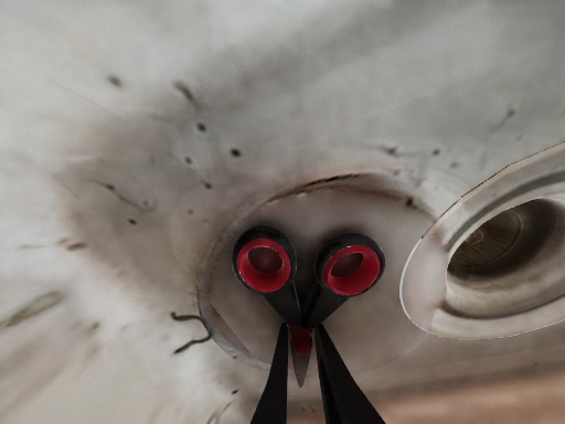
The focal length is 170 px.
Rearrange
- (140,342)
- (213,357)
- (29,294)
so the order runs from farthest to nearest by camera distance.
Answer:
1. (213,357)
2. (140,342)
3. (29,294)

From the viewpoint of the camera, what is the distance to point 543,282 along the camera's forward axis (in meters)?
0.102

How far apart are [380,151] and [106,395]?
0.157 meters

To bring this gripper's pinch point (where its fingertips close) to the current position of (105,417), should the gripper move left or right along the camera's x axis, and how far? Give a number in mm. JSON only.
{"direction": "left", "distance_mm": 89}

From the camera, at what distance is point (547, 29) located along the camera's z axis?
0.047m

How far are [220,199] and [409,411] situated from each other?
8.34 inches

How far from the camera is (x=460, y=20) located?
0.046 m

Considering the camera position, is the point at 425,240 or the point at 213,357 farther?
the point at 213,357

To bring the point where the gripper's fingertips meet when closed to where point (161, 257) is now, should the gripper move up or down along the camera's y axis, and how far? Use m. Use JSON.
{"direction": "up", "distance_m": 0.049}

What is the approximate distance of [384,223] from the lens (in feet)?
0.251

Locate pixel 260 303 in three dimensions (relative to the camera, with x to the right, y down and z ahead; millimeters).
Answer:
(-12, 53, 96)

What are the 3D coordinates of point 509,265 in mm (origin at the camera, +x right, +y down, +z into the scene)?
(154, 36, 113)

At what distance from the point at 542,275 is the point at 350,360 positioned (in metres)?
0.134

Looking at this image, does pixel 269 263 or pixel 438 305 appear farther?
pixel 438 305

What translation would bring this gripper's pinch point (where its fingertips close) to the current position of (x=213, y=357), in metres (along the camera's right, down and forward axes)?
(-0.058, 0.028, 0.011)

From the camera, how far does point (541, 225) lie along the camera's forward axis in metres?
0.100

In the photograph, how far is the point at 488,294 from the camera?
11.1 centimetres

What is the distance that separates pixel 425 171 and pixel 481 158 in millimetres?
21

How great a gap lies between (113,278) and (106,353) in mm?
35

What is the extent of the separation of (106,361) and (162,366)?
29 mm

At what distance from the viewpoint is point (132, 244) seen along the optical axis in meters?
0.077

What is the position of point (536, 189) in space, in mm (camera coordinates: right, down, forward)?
(114, -10, 74)

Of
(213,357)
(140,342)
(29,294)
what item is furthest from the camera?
(213,357)

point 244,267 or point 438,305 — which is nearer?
point 244,267

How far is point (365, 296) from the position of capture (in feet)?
0.316

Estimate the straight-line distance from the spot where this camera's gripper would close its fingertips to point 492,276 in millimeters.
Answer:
139

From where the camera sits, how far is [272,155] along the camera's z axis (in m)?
0.061
